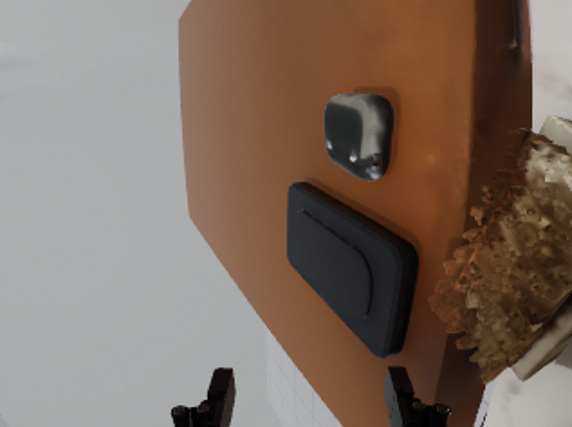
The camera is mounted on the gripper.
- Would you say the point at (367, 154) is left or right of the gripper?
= right
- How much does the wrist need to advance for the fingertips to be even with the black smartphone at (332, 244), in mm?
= 124
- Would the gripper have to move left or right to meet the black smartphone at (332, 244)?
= right
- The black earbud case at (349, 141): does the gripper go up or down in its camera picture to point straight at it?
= up
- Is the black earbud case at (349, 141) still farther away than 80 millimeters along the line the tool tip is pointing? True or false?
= true
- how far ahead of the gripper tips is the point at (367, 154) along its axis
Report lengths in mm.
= 93
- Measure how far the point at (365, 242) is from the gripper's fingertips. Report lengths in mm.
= 104
